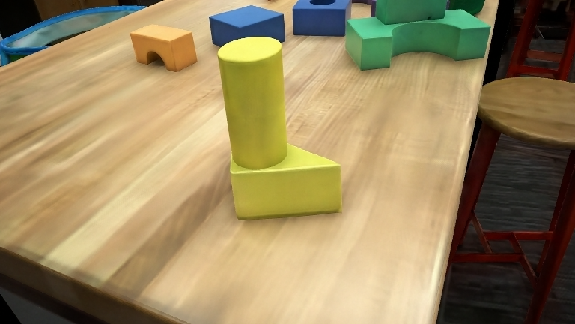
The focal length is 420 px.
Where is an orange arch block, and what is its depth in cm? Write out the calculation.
Position in the image: (164, 46)
Edges: (131, 41), (195, 54)
Size in pixels = √((195 − 131)² + (54 − 41)²) = 65 px
Physical size ≈ 8.4 cm
Depth = focal length × physical size ÷ size in pixels = 420 × 8.4 ÷ 65 = 54.3 cm
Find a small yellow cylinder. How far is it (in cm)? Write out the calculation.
Position in the image: (250, 143)
Edges: (247, 37), (266, 167)
Size in pixels = √((266 − 247)² + (167 − 37)²) = 131 px
Physical size ≈ 8.2 cm
Depth = focal length × physical size ÷ size in pixels = 420 × 8.2 ÷ 131 = 26.3 cm
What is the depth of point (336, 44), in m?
0.567
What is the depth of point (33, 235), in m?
0.292
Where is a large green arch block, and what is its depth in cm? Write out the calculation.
Position in the image: (372, 35)
Edges: (345, 45), (489, 32)
Size in pixels = √((489 − 345)² + (45 − 32)²) = 145 px
Physical size ≈ 16.6 cm
Depth = focal length × physical size ÷ size in pixels = 420 × 16.6 ÷ 145 = 48.1 cm
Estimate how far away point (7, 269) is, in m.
0.301
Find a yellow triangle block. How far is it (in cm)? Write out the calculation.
Position in the image: (285, 195)
Edges: (232, 185), (341, 176)
Size in pixels = √((341 − 232)² + (185 − 176)²) = 109 px
Physical size ≈ 7.2 cm
Depth = focal length × physical size ÷ size in pixels = 420 × 7.2 ÷ 109 = 27.7 cm
